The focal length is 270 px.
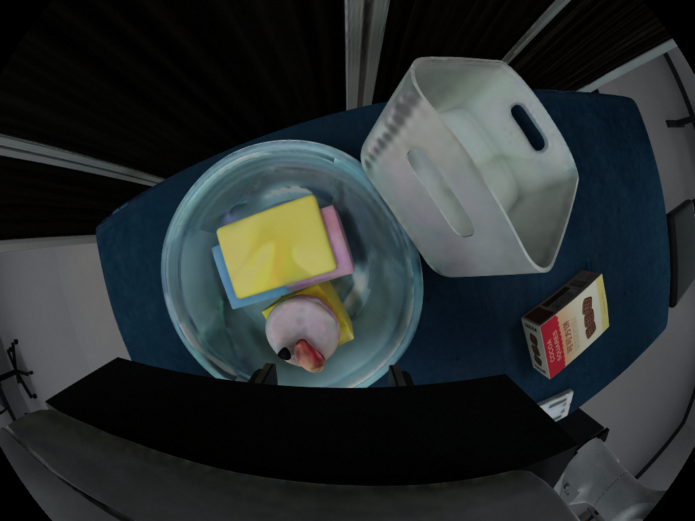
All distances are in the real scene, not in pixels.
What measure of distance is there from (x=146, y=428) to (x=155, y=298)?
39.9 centimetres

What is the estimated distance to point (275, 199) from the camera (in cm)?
31.2

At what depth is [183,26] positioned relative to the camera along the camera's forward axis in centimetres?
17.6

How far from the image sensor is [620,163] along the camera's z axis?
0.314 m

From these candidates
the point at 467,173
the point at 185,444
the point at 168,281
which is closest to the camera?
the point at 185,444

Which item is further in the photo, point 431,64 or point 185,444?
point 431,64

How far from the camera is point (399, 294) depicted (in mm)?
258

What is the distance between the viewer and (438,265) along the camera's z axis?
8.18 inches

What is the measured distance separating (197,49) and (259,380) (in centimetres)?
36.0

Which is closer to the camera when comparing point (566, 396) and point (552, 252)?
point (552, 252)

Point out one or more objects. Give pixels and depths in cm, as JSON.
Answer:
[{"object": "snack box", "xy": [564, 321], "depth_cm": 28.6}, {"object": "toy cake", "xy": [303, 328], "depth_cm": 23.2}, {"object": "yellow block", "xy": [275, 242], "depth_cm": 24.4}, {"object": "white plastic bin", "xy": [425, 162], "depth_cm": 24.8}]

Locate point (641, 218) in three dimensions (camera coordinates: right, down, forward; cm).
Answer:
(61.7, -8.8, 32.2)

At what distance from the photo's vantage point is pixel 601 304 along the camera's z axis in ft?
0.933

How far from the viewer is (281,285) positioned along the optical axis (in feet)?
0.817

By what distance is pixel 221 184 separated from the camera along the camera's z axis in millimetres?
243

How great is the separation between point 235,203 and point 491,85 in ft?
1.118

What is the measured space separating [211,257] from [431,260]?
0.790 ft

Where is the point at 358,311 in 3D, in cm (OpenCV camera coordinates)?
(1.4, 6.2, 32.4)
